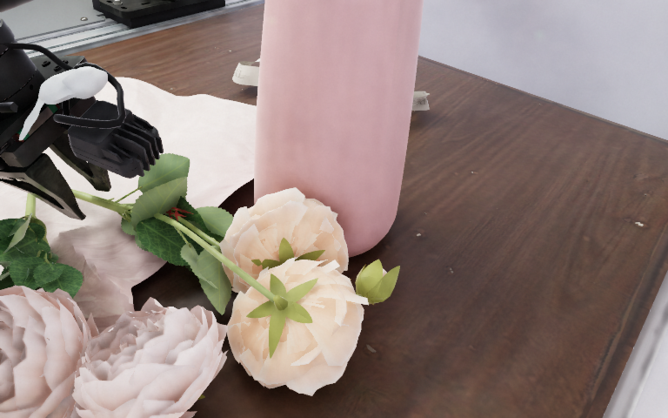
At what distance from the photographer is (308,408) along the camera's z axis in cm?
33.9

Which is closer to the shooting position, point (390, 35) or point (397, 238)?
point (390, 35)

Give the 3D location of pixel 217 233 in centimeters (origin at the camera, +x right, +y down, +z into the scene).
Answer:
(-9.0, 1.9, 43.5)

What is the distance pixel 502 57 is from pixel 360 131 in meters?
0.527

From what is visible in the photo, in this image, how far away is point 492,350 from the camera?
1.272 ft

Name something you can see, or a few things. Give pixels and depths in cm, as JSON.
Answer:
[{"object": "peach peony spray", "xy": [276, 261], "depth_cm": 37.9}]

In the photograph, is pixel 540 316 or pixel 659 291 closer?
pixel 540 316

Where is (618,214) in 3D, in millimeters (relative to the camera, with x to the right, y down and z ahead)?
(270, 5, 536)

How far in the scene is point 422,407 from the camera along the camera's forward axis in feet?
1.136

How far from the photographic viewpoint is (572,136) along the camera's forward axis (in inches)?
26.02

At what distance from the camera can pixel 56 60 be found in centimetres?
35.7

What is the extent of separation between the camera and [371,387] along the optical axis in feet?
1.164

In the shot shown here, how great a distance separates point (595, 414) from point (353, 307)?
166 millimetres

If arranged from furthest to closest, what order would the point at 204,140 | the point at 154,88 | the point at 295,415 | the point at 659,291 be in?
the point at 154,88
the point at 204,140
the point at 659,291
the point at 295,415

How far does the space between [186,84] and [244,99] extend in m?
0.079

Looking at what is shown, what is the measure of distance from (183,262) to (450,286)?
0.200 metres

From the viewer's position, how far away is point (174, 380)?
0.278 m

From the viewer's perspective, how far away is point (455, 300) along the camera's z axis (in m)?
0.425
